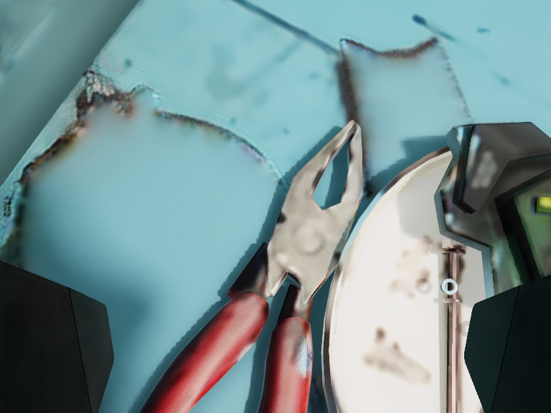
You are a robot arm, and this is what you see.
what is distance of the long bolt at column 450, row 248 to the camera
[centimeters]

23.8 cm.

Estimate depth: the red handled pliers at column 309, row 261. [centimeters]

23.6 cm.

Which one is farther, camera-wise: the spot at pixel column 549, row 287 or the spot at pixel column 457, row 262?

The spot at pixel column 457, row 262.

